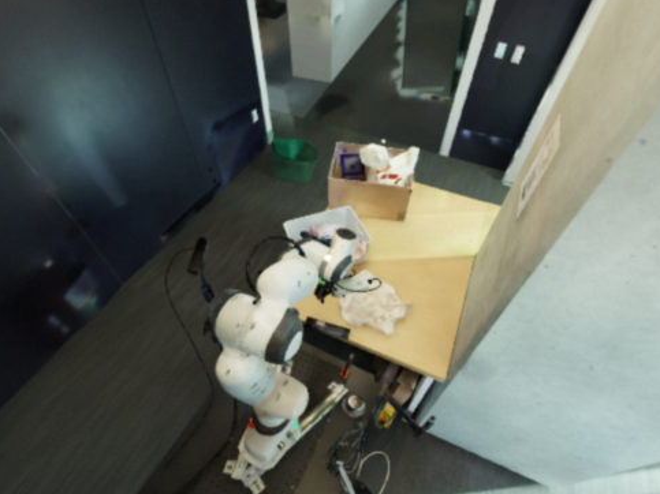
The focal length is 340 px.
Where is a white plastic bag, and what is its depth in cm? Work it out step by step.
Location: (372, 154)
Edge pixels: (363, 162), (413, 167)
Apparent size = √((413 - 363)² + (167 - 162)²) = 50 px
True size ≈ 27.6 cm
Distance from the camera = focal length · true size / apparent size = 340 · 27.6 / 50 = 187.7 cm
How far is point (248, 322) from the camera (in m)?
0.688
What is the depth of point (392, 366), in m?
1.880
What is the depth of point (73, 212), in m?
1.991
